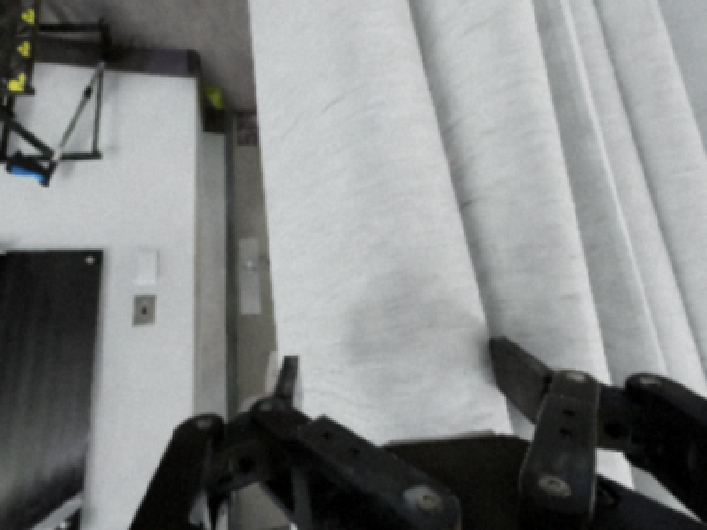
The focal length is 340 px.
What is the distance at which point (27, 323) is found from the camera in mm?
1060

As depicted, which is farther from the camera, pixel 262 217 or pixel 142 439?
pixel 262 217

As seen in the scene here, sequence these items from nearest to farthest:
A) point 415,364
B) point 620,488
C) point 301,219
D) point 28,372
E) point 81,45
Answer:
point 620,488
point 415,364
point 301,219
point 28,372
point 81,45

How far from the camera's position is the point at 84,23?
1349mm

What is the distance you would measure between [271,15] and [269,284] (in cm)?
157.7

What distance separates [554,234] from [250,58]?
1862 millimetres

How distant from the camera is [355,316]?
0.172 meters

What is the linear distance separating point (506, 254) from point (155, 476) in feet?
0.542

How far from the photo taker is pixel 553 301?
0.531 feet

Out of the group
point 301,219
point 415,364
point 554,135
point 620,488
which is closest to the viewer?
point 620,488

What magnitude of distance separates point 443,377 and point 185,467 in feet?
0.345

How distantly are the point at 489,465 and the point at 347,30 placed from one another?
0.707 feet

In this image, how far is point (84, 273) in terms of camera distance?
115.0cm

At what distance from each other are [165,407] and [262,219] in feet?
3.360

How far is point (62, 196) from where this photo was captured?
3.993 ft

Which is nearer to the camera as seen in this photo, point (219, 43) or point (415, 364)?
point (415, 364)

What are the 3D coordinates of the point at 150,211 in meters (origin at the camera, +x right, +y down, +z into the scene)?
(-0.807, -0.210, 1.296)

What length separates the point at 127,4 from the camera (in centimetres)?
130.7

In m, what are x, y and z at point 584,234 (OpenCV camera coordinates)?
(0.198, -0.026, 0.307)

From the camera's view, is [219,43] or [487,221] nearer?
[487,221]

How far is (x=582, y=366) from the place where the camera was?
0.510 feet

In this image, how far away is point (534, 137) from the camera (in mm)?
173

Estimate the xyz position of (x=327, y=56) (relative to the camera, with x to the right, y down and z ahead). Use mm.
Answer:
(-16, -121, 198)
